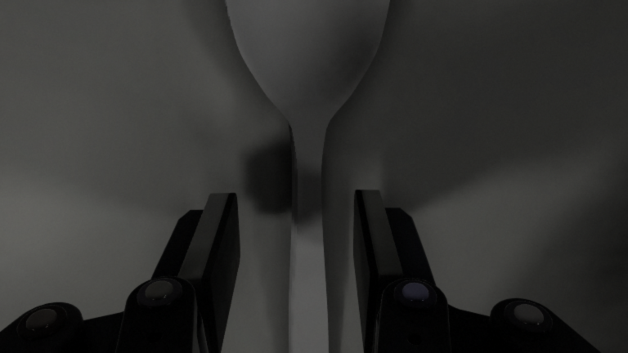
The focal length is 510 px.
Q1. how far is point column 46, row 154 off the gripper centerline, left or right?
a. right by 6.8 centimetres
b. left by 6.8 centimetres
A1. b

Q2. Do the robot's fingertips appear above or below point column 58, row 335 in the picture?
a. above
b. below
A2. a

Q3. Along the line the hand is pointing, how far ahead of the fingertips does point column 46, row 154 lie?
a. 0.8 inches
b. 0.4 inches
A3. b

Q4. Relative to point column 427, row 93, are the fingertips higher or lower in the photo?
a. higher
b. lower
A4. b

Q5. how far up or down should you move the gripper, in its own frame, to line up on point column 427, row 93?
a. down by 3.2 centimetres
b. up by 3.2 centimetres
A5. b

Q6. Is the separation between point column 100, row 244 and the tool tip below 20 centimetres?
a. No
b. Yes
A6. b

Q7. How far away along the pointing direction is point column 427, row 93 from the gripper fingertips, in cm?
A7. 1.1 centimetres

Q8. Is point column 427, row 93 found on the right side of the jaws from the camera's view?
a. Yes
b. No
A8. a

